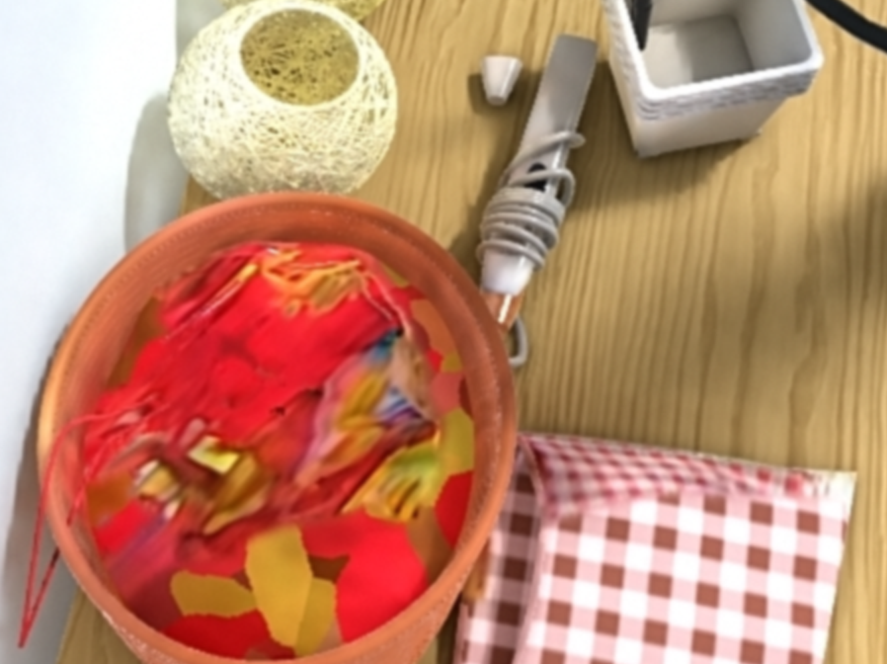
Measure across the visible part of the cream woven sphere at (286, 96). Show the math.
True span ≈ 12.8 cm
Edge pixels: (168, 101), (396, 93)
Span in the image = √((396 − 168)² + (101 − 93)²) = 228 px
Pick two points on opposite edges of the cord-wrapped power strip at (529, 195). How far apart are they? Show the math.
True span ≈ 4.5 cm
Edge pixels: (496, 186), (566, 206)
Span in the image = √((566 − 496)² + (206 − 186)²) = 73 px
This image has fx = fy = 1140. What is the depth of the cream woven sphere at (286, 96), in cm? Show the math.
Depth = focal length × true span / span in the image = 1140 × 12.8 / 228 = 64.0 cm
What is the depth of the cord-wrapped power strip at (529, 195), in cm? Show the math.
Depth = focal length × true span / span in the image = 1140 × 4.5 / 73 = 70.3 cm
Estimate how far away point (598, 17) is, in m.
0.744
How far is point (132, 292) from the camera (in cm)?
62.6
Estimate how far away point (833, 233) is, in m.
0.672
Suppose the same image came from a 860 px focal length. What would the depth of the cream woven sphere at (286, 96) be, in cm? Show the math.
Depth = focal length × true span / span in the image = 860 × 12.8 / 228 = 48.3 cm
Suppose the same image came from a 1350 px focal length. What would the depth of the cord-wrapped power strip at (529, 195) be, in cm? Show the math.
Depth = focal length × true span / span in the image = 1350 × 4.5 / 73 = 83.2 cm
